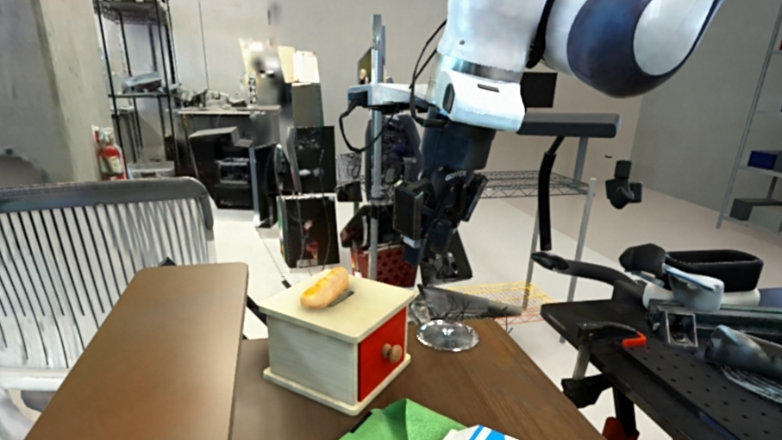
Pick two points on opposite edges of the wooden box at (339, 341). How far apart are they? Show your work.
Real size ≈ 20.8 cm
Opposite edges: (266, 323), (410, 360)
Size in the image = sqrt((410 - 266)^2 + (360 - 323)^2) = 149 px
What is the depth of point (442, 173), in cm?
50.4
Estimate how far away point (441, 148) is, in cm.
48.9
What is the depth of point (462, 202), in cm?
55.3
